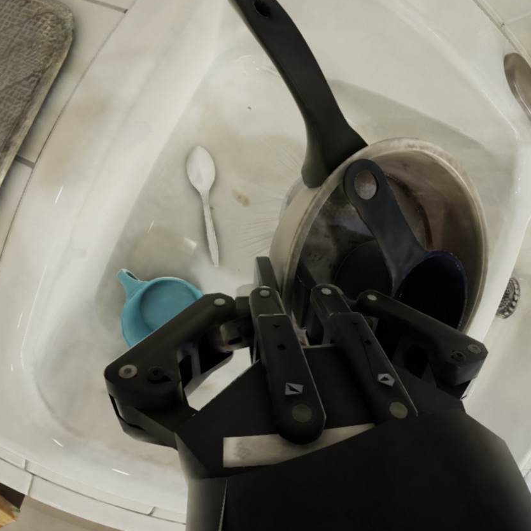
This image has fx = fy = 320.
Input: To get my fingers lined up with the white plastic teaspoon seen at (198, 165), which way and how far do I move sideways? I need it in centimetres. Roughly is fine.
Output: Something like 5 centimetres left.
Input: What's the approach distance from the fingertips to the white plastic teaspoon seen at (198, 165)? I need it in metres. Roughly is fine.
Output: The white plastic teaspoon seen at (198, 165): 0.22 metres.
